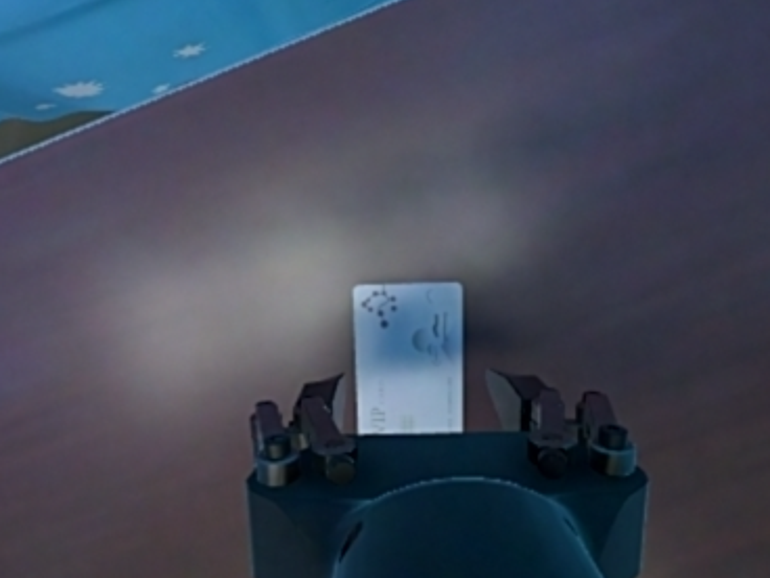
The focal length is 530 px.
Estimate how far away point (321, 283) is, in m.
0.264
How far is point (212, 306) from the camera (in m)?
0.266
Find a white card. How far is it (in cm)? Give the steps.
Pixel: (392, 357)
Opposite edges: (355, 358), (462, 358)
Size in pixels = 462 − 355 = 107 px
Physical size ≈ 5.4 cm
Depth = focal length × physical size / size in pixels = 530 × 5.4 / 107 = 26.7 cm
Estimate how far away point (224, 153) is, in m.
0.252
